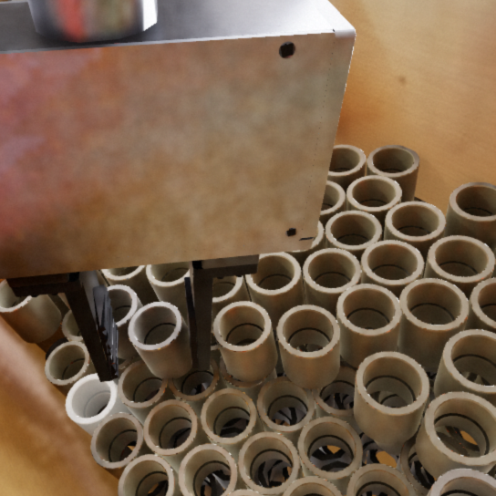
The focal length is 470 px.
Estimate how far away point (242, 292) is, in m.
0.272
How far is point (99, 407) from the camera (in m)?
0.319
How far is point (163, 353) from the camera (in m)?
0.259
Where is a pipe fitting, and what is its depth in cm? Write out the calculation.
Pixel: (146, 333)
Edge pixels: (142, 307), (186, 372)
Size in the image = √((186 − 142)² + (372 − 307)²) = 78 px
Actual size ≈ 4.8 cm
Distance = focal length × actual size ÷ size in the image = 470 × 4.8 ÷ 78 = 28.9 cm
